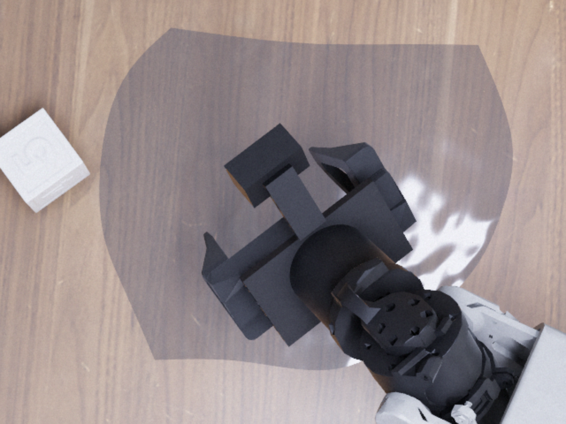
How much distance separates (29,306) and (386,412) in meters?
0.39

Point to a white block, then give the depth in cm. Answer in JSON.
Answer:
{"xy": [33, 142], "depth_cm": 106.2}

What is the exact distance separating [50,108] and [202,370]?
0.760ft

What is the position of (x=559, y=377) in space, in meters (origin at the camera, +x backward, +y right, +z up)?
(-0.802, 0.152, -0.091)

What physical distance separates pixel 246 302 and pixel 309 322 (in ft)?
0.14

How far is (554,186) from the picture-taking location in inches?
44.09

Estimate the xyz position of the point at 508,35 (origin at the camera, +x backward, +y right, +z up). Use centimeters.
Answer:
(-113.6, 17.6, 13.7)

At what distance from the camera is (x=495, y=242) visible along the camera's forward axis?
111.2 cm

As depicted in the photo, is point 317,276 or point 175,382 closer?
point 317,276

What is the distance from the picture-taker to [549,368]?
80.4 cm

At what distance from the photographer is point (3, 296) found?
1097mm

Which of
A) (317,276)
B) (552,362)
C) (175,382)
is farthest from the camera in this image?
(175,382)

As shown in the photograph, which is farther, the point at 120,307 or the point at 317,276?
the point at 120,307

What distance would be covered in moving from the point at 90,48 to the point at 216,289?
0.977 ft

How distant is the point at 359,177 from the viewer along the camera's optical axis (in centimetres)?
93.5

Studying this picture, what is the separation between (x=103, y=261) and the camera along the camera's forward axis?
1.10 m

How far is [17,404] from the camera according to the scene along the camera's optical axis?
1.08 metres

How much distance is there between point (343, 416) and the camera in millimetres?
1090
